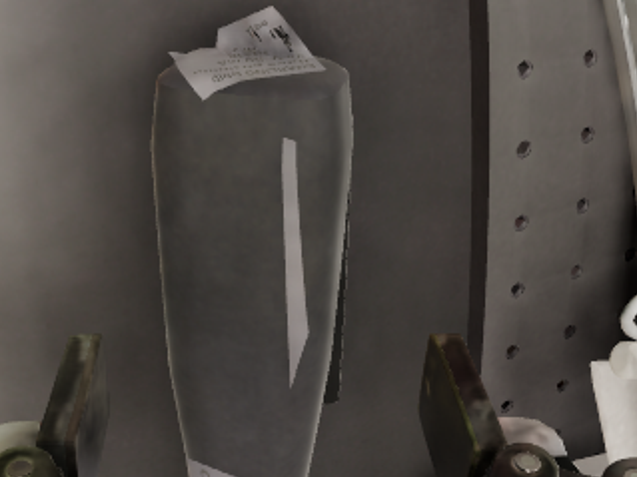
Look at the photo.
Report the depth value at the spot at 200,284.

189 mm

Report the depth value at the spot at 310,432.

216 mm

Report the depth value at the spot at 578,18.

224 mm

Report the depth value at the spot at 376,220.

241 mm

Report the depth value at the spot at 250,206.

176 mm

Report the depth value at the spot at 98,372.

150 mm

